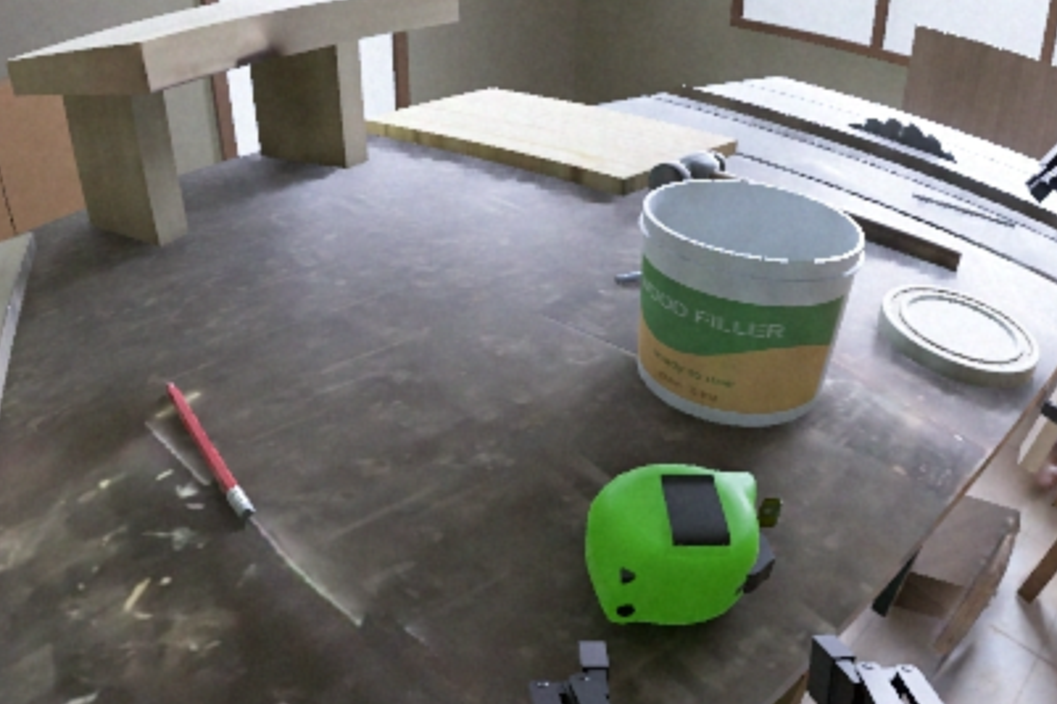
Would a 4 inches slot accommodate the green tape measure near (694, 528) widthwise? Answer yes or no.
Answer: Yes.
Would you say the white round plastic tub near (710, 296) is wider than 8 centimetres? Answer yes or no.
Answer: Yes.
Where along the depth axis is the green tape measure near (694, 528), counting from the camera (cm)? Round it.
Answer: 25 centimetres.
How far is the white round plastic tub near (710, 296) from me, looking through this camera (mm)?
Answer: 318 millimetres.
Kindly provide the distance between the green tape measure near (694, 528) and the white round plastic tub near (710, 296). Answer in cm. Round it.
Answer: 12 centimetres.
